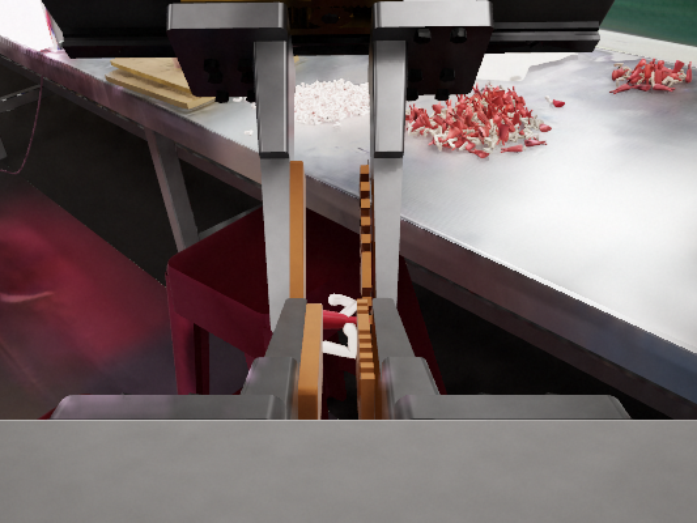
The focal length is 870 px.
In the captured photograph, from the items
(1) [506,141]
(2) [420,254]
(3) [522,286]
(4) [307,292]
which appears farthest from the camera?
(4) [307,292]

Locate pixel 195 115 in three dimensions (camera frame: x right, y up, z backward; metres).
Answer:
(-0.132, 0.126, -0.751)

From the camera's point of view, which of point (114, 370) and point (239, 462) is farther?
point (114, 370)

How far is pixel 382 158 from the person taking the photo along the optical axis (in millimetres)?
196

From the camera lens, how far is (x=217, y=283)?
1.134 m

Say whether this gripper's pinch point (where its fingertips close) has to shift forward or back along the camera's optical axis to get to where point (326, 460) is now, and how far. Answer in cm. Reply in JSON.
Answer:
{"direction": "back", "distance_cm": 9.1}

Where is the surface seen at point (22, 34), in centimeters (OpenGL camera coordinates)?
(-40.0, 27.9, -106.5)

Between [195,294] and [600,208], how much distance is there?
28.91 inches

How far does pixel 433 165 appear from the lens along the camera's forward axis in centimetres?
60.6

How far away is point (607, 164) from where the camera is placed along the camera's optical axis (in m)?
0.573

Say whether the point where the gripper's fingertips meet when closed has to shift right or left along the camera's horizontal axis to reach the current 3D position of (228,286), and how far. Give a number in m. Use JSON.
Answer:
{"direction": "left", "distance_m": 0.154}

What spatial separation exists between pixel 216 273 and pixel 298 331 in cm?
102.0

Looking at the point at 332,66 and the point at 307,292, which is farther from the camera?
the point at 307,292

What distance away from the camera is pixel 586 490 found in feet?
0.242

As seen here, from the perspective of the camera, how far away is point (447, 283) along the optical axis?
1.487 m

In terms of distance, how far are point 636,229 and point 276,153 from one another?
35.7 centimetres

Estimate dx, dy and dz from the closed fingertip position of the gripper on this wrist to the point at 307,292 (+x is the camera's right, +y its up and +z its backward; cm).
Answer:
(-4.9, -2.4, -92.2)

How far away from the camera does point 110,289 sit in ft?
6.748

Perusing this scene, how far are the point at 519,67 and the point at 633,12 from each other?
0.628ft

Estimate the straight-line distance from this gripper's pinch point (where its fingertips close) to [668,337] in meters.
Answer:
0.291

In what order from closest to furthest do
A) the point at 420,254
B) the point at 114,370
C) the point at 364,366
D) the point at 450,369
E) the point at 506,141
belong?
the point at 364,366, the point at 420,254, the point at 506,141, the point at 450,369, the point at 114,370

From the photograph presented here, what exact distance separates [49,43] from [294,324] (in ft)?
3.152

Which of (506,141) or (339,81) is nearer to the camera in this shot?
(506,141)

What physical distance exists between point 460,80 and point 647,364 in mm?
263

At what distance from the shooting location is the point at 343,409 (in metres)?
1.584

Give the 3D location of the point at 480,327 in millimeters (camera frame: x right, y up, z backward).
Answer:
(263, -132, -1738)

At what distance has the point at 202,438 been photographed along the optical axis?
0.082m
